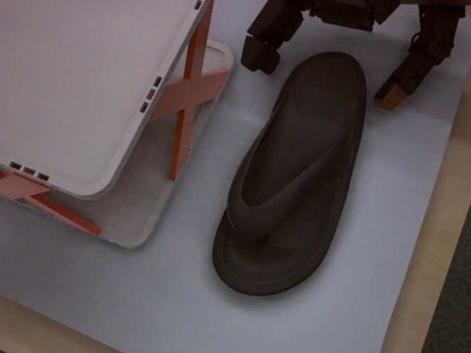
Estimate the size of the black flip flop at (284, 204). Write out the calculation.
Real span ≈ 28.2 cm
Edges: (254, 295), (335, 51)
Apparent span = √((335 − 254)² + (295 − 51)²) = 257 px
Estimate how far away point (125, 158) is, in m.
0.527
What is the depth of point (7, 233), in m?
0.689
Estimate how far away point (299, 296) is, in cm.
64.6
